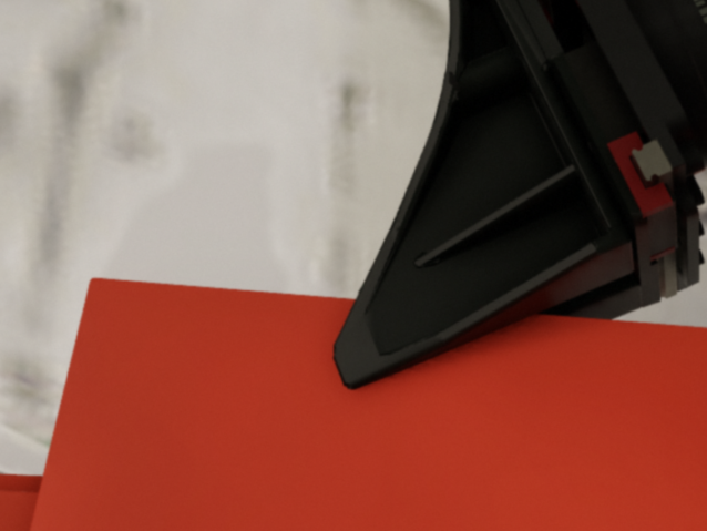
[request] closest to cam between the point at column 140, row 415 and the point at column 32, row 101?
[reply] The point at column 140, row 415.
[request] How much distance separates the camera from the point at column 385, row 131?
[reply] 63.9 centimeters.
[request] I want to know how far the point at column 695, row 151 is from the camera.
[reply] 37.4 centimeters.
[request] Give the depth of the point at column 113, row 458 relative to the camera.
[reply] 40.0 centimeters.
